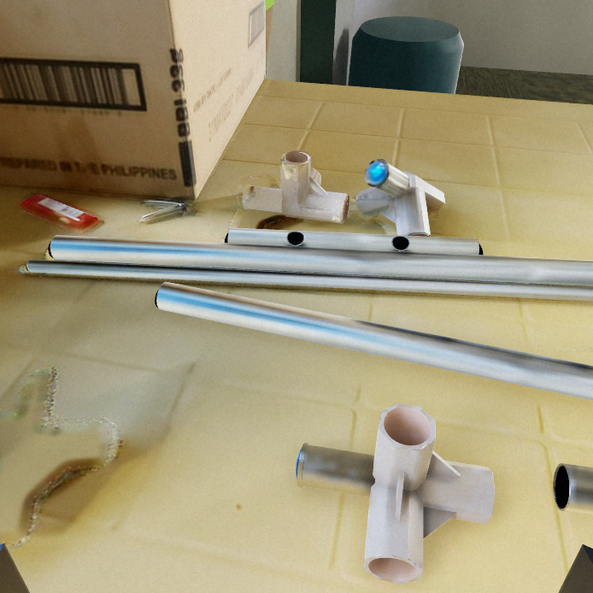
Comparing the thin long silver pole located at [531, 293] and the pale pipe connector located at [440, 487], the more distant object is the thin long silver pole.
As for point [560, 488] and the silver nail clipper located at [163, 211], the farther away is the silver nail clipper located at [163, 211].
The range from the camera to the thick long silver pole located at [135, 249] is four hundred nine millimetres.
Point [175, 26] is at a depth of four hundred one millimetres.
